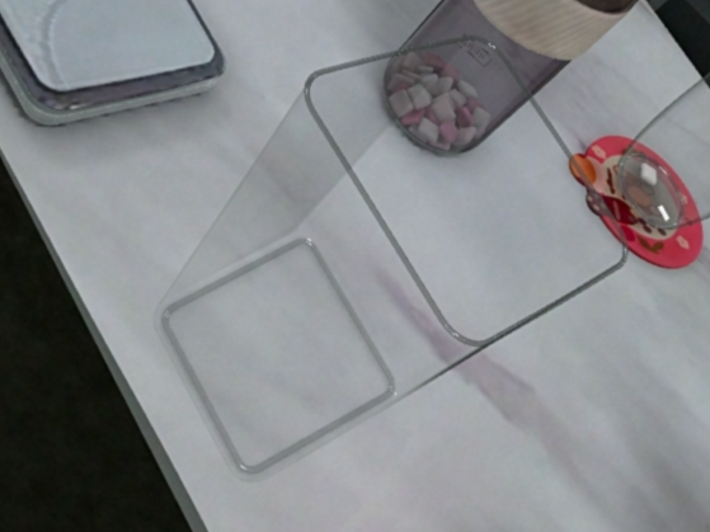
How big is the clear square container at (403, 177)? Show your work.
Real size: about 20.2 cm
Opposite edges: (166, 350), (549, 120)
Apparent size = sqrt((549 - 166)^2 + (350 - 120)^2) = 447 px
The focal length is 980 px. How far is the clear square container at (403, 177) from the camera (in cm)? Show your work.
Distance = focal length * real size / apparent size = 980 * 20.2 / 447 = 44.3 cm
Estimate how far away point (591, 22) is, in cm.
52.5
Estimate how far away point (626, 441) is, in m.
0.59
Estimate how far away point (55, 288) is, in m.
1.24
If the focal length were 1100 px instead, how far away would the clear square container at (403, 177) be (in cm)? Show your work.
Distance = focal length * real size / apparent size = 1100 * 20.2 / 447 = 49.7 cm
